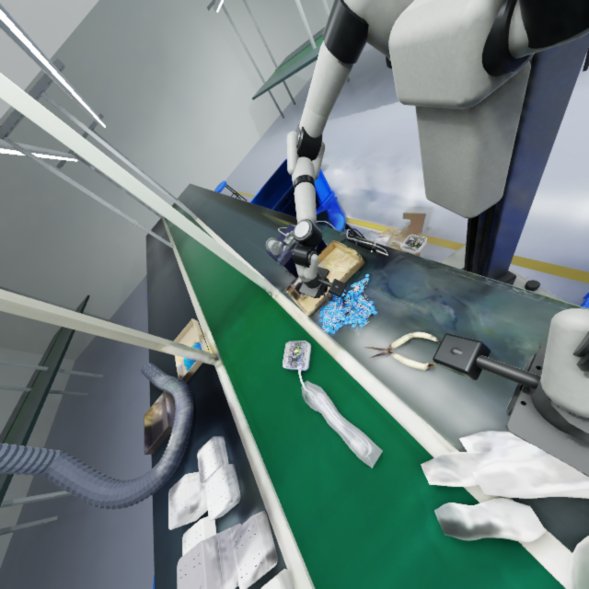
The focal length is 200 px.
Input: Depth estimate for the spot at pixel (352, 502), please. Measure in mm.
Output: 468 millimetres.
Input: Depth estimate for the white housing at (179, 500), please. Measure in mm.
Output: 620 millimetres.
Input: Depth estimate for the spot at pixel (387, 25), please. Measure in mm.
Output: 374 millimetres.
